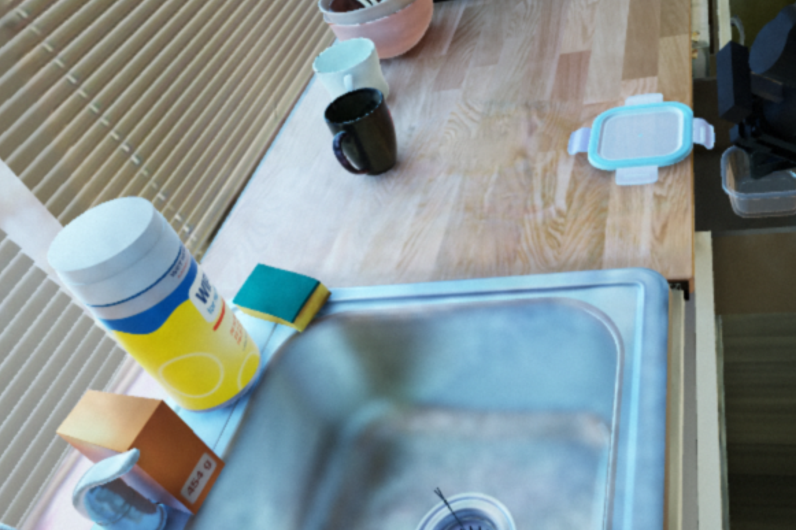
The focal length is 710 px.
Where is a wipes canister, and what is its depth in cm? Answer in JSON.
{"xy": [154, 266], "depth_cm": 64.1}
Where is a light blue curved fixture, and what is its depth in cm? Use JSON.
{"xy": [145, 519], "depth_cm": 66.1}
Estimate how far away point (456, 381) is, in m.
0.872
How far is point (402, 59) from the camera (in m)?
1.225
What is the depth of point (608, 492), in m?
0.583
